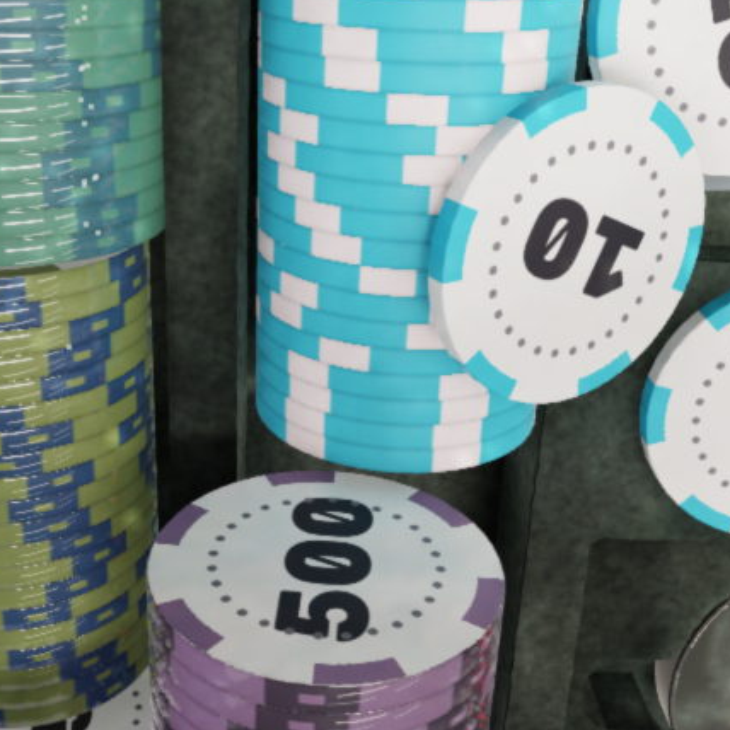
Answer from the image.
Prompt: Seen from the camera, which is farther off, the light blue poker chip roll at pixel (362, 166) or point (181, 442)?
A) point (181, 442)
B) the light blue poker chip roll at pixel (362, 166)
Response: A

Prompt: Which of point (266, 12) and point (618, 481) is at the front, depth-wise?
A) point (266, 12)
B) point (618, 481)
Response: A

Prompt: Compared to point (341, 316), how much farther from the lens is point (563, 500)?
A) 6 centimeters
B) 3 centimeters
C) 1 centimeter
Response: B

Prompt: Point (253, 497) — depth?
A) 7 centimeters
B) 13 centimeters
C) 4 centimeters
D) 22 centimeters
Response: B

